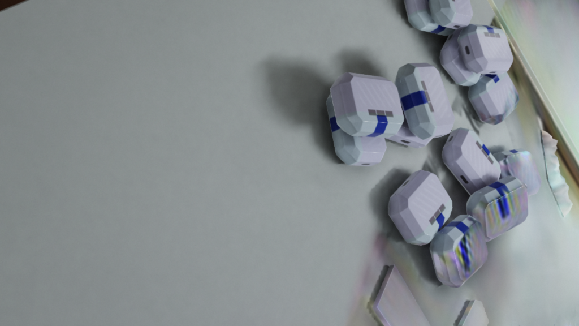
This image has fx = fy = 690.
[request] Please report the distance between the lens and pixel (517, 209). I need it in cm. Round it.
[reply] 56
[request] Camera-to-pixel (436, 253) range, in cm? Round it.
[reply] 50
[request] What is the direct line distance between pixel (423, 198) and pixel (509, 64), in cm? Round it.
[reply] 18
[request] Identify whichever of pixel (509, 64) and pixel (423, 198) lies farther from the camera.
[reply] pixel (509, 64)
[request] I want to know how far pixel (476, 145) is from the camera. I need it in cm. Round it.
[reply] 57
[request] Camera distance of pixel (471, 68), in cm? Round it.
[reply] 59
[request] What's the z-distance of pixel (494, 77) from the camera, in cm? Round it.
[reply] 62
